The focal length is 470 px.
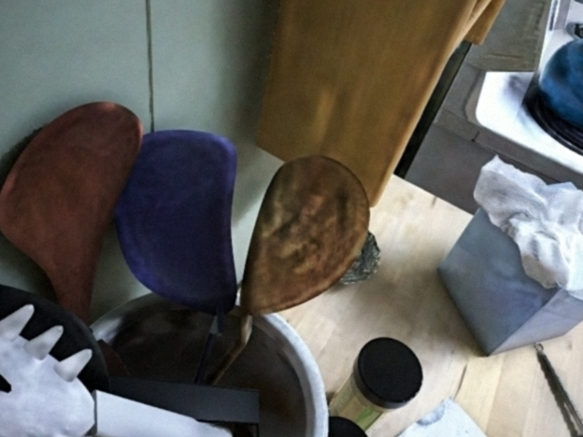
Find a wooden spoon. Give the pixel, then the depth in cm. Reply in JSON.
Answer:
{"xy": [289, 223], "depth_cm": 24.2}

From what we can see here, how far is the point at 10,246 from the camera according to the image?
179mm

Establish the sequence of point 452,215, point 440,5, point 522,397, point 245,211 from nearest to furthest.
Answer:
point 440,5, point 245,211, point 522,397, point 452,215

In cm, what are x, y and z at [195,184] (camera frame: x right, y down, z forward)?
(-4.7, -1.7, 23.5)

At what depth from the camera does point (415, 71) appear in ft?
0.815

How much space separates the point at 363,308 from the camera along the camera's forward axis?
0.500 meters

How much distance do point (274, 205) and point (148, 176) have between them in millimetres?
64

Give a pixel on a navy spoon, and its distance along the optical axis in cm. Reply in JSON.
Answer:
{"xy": [183, 223], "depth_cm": 23.7}

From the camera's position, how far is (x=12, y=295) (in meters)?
0.179

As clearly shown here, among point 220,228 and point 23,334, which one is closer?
point 23,334

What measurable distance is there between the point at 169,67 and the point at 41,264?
0.097 meters

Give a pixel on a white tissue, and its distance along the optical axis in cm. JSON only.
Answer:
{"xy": [533, 221], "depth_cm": 42.4}

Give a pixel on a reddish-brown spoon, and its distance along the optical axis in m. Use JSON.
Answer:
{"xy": [47, 180], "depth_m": 0.170}

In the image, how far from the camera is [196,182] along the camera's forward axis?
0.770 ft

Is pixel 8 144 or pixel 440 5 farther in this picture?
pixel 440 5

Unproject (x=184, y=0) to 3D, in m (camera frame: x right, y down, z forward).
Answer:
(-0.044, -0.089, 0.194)

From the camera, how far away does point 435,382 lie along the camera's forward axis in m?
0.459

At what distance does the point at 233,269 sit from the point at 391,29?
149 mm

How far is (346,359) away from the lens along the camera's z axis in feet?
1.503

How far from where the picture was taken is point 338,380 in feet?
1.454

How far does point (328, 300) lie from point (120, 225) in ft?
1.027
